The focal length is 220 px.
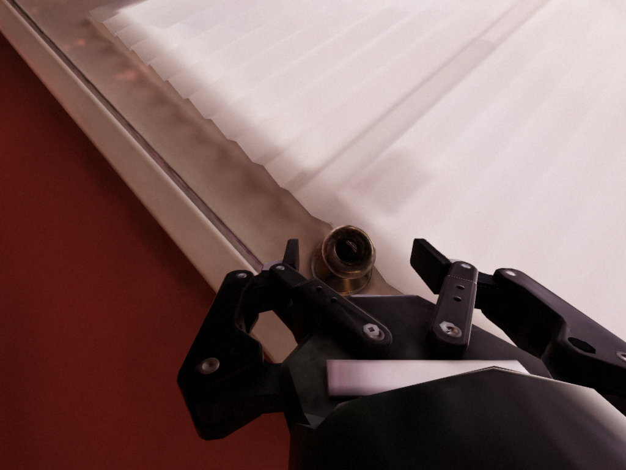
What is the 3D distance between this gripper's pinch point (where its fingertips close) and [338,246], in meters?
0.026

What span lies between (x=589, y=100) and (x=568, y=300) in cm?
32.5

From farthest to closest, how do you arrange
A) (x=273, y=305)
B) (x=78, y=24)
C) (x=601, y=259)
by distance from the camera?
(x=78, y=24) → (x=601, y=259) → (x=273, y=305)

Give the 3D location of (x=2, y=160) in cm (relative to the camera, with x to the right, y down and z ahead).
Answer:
(-41.2, -9.9, 29.5)

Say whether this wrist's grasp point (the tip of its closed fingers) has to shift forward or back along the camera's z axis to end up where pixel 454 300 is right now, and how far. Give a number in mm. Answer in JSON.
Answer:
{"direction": "back", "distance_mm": 87}

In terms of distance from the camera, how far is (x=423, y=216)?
0.247 m

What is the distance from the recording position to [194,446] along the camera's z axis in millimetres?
186

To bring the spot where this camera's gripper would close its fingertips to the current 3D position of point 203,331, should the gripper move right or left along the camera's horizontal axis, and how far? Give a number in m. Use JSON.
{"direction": "left", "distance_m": 0.068}

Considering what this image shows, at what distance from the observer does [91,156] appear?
29.8 cm

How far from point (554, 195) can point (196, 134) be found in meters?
0.460

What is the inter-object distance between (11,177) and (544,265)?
0.645 metres

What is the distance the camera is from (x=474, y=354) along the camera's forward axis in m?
0.070

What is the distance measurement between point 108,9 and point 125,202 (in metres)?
0.408

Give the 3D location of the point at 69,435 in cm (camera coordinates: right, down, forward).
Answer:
(-20.6, 17.0, 18.8)

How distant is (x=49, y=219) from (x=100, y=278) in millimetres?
110

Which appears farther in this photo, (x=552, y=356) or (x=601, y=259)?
(x=601, y=259)

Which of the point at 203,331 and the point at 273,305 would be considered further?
the point at 273,305

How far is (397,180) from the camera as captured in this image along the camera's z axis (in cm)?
26.6

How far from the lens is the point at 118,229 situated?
259 millimetres

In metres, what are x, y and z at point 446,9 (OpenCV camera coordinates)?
(0.244, -0.411, 0.405)

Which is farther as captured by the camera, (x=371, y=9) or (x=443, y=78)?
(x=371, y=9)

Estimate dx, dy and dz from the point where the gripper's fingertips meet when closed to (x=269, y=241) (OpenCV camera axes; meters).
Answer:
(-0.081, 0.001, 0.084)

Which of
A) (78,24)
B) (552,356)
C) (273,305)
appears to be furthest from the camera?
(78,24)

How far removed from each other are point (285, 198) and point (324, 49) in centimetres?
26.1

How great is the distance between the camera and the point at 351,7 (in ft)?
1.294

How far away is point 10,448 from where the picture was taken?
18.5cm

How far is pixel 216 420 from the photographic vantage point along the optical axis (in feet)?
0.216
